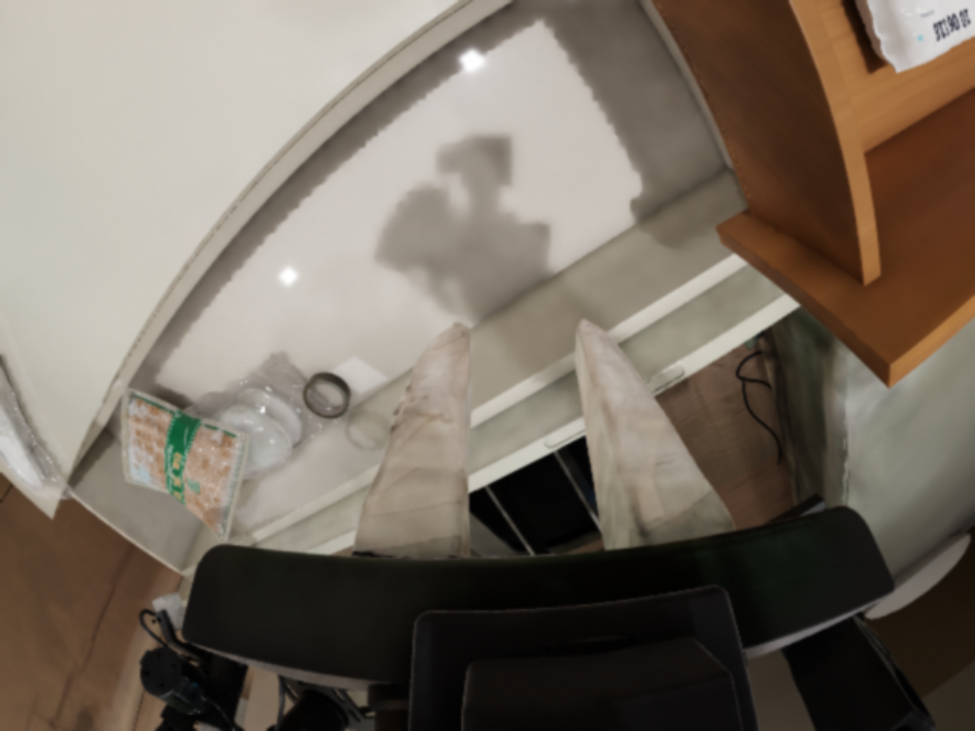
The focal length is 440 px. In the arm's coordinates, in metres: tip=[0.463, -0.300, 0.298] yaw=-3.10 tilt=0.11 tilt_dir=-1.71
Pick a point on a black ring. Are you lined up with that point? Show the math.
Black ring: pixel (340, 386)
Where the gripper would land: (484, 167)
Gap right in the image ~ -0.189 m
Gap up in the image ~ -0.245 m
Image right, in the arm's axes = (cos(yaw), sin(yaw)) = (cos(-3.10), sin(-3.10)) = (-0.999, -0.042)
Image up, in the arm's axes = (-sin(yaw), cos(yaw)) = (0.042, -0.999)
Move = gap right * image right + gap up * image up = -0.189 * (-0.999, -0.042) + (-0.245) * (0.042, -0.999) = (0.179, 0.253) m
Goal = tip + move = (0.463, -0.300) + (0.179, 0.253) = (0.642, -0.047) m
Distance to move = sqrt(0.179**2 + 0.253**2) = 0.310 m
Lined up (within 0.02 m)? 0.310 >= 0.02, so no
